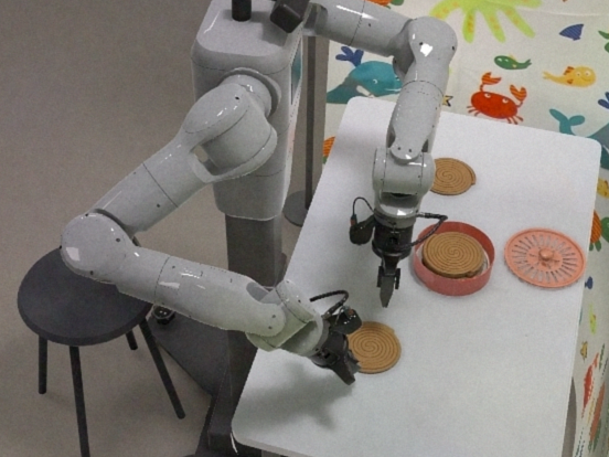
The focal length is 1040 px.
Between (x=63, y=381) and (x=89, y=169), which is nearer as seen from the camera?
(x=63, y=381)

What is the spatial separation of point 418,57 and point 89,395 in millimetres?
1350

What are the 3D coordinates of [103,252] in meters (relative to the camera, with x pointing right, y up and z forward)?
(-0.314, -0.037, 1.620)

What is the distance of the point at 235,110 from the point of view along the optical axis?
1620mm

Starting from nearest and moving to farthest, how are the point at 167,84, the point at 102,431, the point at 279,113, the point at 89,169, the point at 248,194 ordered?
the point at 279,113 → the point at 248,194 → the point at 102,431 → the point at 89,169 → the point at 167,84

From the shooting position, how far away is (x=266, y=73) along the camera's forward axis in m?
1.72

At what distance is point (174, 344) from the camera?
2793 mm

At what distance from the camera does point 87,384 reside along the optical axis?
2750 mm

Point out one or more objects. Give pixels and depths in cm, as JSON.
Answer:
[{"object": "brown mosquito coil", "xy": [442, 256], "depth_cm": 202.9}, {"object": "pink slotted lid", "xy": [547, 259], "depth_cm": 206.7}, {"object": "pink round box", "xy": [448, 226], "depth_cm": 208.5}]

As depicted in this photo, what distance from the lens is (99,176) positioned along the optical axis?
3325 millimetres

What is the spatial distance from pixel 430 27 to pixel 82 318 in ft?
3.29

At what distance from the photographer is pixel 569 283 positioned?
202.0 centimetres

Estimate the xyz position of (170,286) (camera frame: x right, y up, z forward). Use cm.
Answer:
(-20.9, -9.0, 161.7)

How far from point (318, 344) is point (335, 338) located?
4.9 centimetres

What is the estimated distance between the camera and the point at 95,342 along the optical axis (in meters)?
2.28

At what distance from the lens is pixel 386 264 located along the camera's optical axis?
5.977 feet

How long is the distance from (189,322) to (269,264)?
0.78 metres
